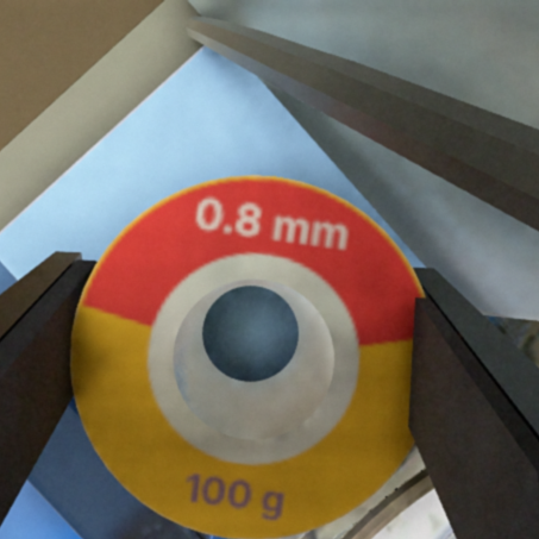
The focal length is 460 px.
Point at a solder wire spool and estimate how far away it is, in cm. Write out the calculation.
Position in the image: (162, 431)
Edge pixels: (232, 538), (258, 175)
Size in the image = sqrt((258 - 232)**2 + (538 - 175)**2) = 364 px
True size ~ 5.0 cm
Distance = focal length * true size / size in the image = 460 * 5.0 / 364 = 6.3 cm
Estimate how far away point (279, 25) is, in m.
0.095
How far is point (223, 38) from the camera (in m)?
0.075
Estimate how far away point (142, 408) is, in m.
0.063
